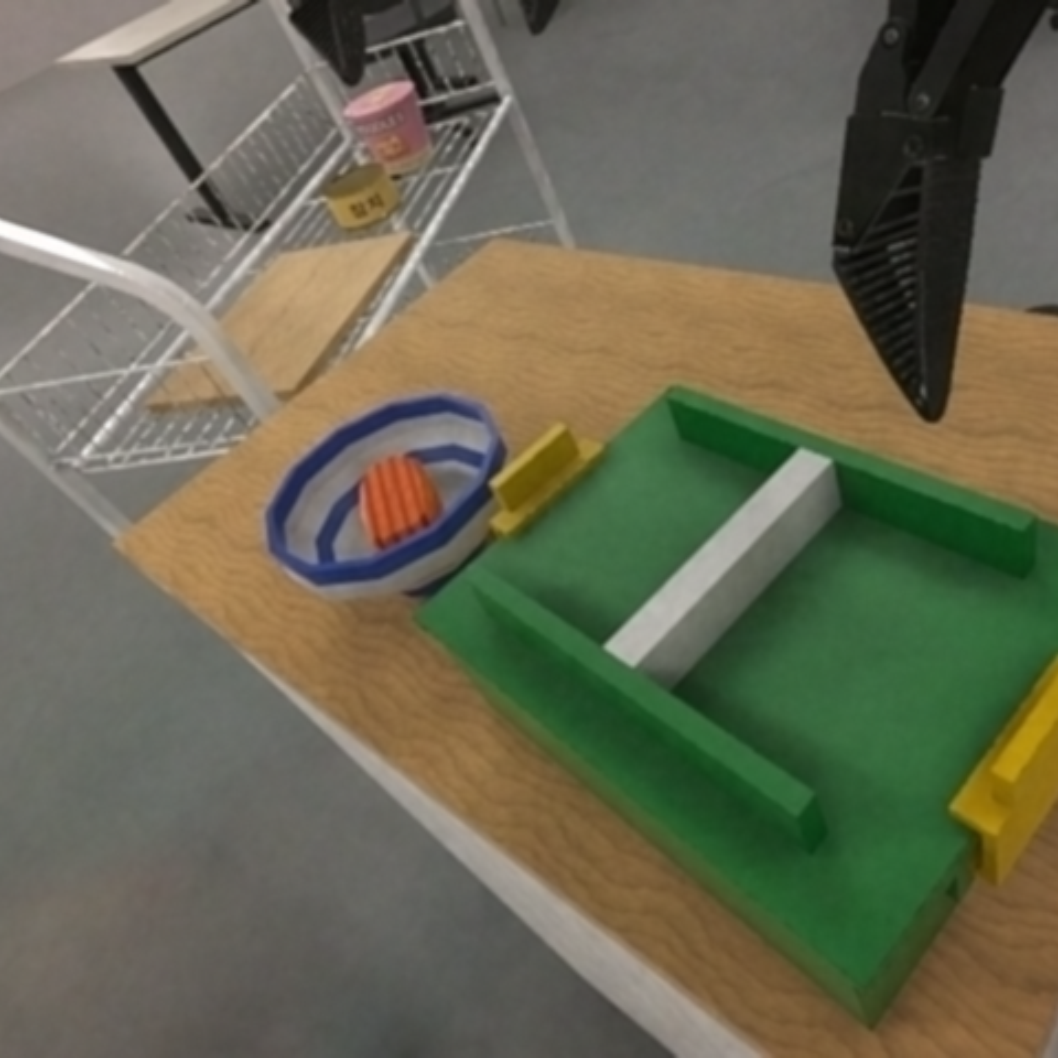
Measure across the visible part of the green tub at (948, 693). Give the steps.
Actual span ≈ 14.7 cm
Opposite edges: (626, 821), (923, 474)
Span in pixels = sqrt((923 - 626)^2 + (821 - 474)^2) = 457 px
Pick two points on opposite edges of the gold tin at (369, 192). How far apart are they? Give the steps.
Actual span ≈ 7.2 cm
Opposite edges: (332, 211), (392, 181)
Span in pixels = sqrt((392 - 332)^2 + (211 - 181)^2) = 67 px
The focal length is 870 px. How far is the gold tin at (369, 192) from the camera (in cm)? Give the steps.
Distance = focal length * actual span / span in pixels = 870 * 7.2 / 67 = 93.5 cm
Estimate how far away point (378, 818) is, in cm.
146.4
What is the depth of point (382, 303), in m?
0.81
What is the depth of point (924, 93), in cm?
20.0
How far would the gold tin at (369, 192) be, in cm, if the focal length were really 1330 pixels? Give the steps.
Distance = focal length * actual span / span in pixels = 1330 * 7.2 / 67 = 142.9 cm
